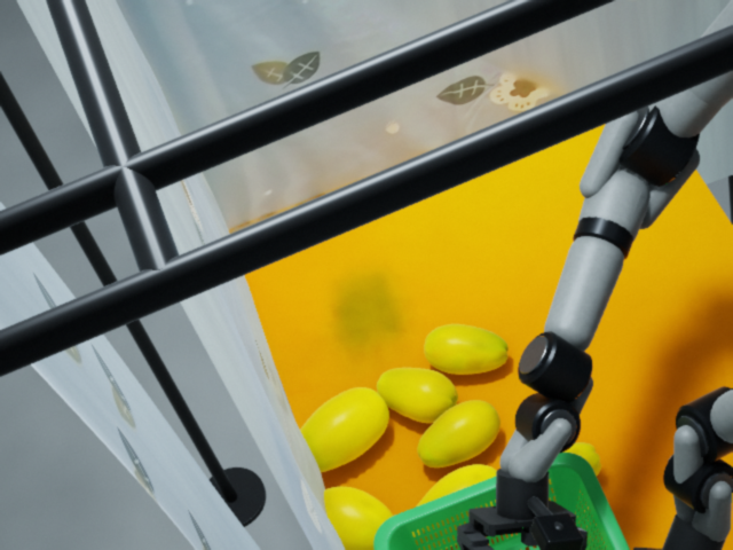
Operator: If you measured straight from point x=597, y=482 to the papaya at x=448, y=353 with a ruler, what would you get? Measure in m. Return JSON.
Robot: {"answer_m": 0.29}
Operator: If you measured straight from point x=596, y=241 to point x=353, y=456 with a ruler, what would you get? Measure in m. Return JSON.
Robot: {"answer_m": 0.44}
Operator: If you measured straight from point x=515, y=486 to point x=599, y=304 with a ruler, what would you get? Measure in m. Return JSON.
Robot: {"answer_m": 0.22}
